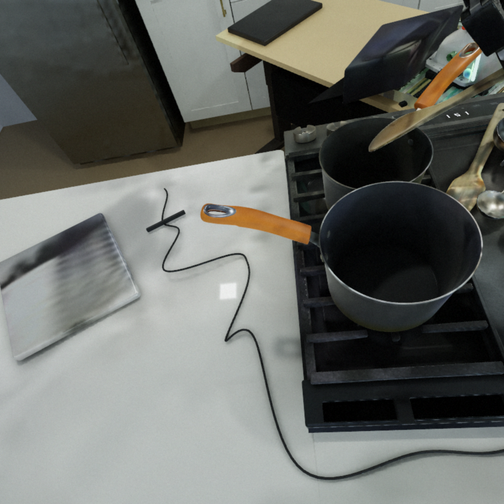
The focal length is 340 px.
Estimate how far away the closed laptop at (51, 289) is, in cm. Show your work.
Real size: about 26.0 cm
Edge pixels: (5, 313), (123, 254)
Apparent size = sqrt((123 - 5)^2 + (313 - 254)^2) = 132 px
Distance from the camera = focal length * real size / apparent size = 340 * 26.0 / 132 = 67.0 cm
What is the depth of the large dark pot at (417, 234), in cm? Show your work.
Real size: about 17.5 cm
Edge pixels: (338, 200), (353, 321)
Apparent size = sqrt((353 - 338)^2 + (321 - 200)^2) = 122 px
Distance from the camera = focal length * real size / apparent size = 340 * 17.5 / 122 = 48.8 cm
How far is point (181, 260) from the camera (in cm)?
69.1
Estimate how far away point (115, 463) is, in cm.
52.2
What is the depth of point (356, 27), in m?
1.34
